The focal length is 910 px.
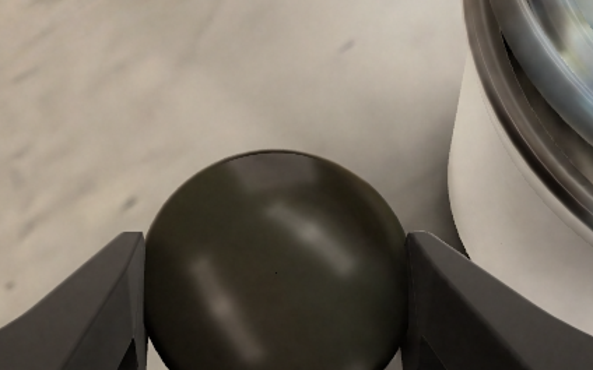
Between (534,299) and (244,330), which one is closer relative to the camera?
(244,330)

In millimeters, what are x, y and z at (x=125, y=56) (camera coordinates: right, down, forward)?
(-39, -29, 206)

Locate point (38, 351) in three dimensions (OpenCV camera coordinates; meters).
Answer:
(-0.021, 0.014, 0.074)

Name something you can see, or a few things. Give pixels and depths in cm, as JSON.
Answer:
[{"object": "black cap", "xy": [239, 274], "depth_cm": 11.5}]

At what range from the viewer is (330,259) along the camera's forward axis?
0.116 m

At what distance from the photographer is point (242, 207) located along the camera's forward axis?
0.118m

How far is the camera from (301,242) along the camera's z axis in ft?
0.383

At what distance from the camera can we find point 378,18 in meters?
0.214

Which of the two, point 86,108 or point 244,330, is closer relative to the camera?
point 244,330

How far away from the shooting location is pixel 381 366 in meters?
0.113

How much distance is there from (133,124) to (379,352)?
10.5 cm

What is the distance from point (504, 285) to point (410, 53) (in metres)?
0.125

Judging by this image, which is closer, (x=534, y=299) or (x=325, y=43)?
(x=534, y=299)

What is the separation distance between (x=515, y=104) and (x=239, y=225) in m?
0.041

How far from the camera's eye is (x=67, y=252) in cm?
19.0

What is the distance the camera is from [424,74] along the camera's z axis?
0.690ft

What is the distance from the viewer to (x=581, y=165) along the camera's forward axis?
135 millimetres

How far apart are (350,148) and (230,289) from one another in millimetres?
93
